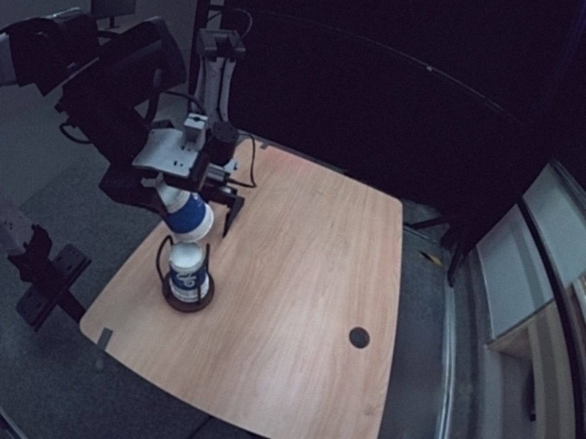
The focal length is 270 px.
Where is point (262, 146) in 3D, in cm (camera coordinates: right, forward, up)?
(-10.5, 91.1, 25.5)

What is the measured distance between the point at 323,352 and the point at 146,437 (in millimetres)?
790

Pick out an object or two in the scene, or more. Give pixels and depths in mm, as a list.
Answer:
- brown round cup holder [174, 303]: 455 mm

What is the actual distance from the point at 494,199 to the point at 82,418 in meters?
2.375

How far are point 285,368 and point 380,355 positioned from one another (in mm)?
203

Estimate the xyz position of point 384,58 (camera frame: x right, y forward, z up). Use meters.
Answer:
(0.592, 1.457, 1.045)

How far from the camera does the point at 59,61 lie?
0.424 ft

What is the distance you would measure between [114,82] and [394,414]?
1325 mm

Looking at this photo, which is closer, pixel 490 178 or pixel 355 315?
pixel 355 315

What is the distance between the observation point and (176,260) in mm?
407

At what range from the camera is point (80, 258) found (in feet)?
1.459

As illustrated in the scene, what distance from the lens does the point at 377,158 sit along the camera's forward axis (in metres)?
1.871

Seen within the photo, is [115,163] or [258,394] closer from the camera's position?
[115,163]

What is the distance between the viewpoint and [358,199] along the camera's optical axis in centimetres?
84.0

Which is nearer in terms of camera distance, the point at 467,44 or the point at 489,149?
the point at 467,44

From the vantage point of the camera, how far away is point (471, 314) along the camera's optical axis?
1351mm

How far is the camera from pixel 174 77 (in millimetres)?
186

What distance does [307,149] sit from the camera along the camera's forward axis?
81.81 inches
